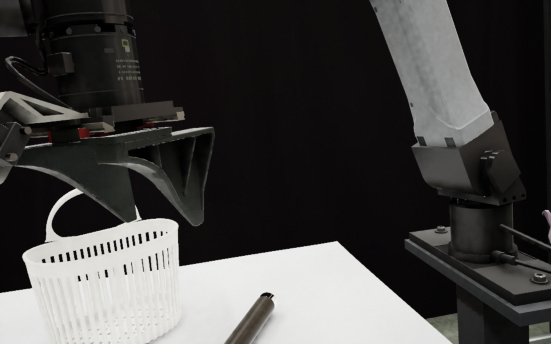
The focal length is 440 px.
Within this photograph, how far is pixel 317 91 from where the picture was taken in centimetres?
135.1

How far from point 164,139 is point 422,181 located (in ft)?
4.161

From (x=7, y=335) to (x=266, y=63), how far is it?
1036 mm

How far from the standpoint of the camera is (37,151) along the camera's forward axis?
319 millimetres

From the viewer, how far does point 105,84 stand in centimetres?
29.5

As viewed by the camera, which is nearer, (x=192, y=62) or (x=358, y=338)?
(x=358, y=338)

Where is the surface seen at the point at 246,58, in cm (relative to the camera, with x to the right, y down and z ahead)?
(-8.9, -34.2, 133.7)

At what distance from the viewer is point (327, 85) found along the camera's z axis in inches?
52.95

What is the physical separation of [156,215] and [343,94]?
2.193 ft

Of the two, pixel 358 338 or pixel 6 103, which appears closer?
pixel 6 103

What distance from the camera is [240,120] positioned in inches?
52.41

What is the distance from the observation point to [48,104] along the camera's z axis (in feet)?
0.841

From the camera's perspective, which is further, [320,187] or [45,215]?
[320,187]

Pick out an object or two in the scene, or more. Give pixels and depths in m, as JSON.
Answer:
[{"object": "dark comb", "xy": [259, 309], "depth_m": 0.401}, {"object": "white plastic basket", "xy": [66, 330], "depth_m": 0.370}]

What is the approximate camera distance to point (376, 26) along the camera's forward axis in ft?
4.491

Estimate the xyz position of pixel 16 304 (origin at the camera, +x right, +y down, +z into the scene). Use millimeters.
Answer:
(-306, 157, 523)

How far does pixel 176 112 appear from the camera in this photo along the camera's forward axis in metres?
0.338

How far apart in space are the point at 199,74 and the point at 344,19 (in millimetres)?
466
